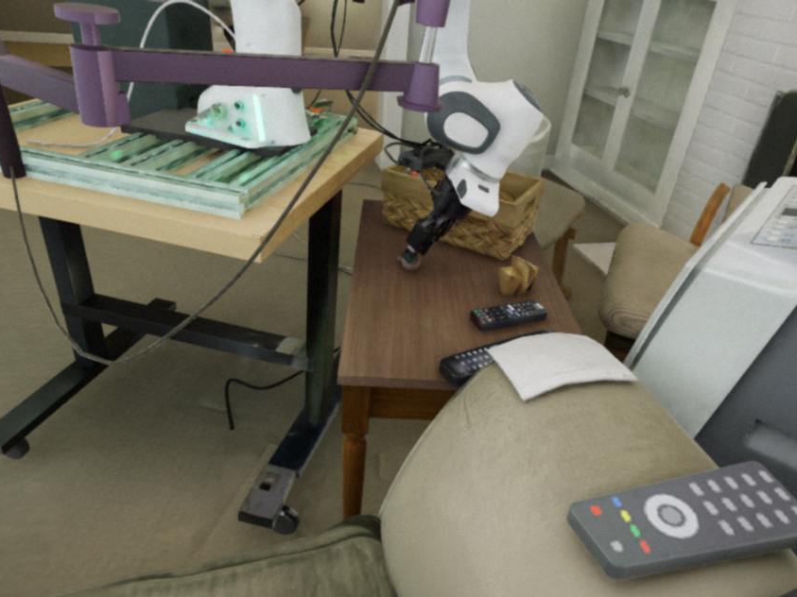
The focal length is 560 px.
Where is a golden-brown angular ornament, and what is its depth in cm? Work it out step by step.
Pixel: (511, 281)
Endpoints: (506, 296), (524, 259)
Size in pixels = √((524 - 506)² + (296 - 259)²) = 41 px
Physical size ≈ 7.8 cm
Depth = focal length · physical size / size in pixels = 560 · 7.8 / 41 = 106.5 cm
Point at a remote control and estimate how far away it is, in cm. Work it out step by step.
Pixel: (753, 504)
Endpoints: (685, 476), (701, 564)
Size in pixels = √((701 - 685)² + (564 - 476)²) = 89 px
Physical size ≈ 7.3 cm
Depth = focal length · physical size / size in pixels = 560 · 7.3 / 89 = 45.9 cm
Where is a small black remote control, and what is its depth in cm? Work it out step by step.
Pixel: (496, 313)
Endpoints: (471, 321), (544, 308)
Size in pixels = √((544 - 471)² + (321 - 308)²) = 74 px
Physical size ≈ 13.2 cm
Depth = focal length · physical size / size in pixels = 560 · 13.2 / 74 = 99.9 cm
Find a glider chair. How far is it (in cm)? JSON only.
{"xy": [737, 197], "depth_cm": 151.6}
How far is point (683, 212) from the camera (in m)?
2.561
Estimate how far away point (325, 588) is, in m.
0.677
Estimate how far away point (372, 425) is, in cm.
152.3
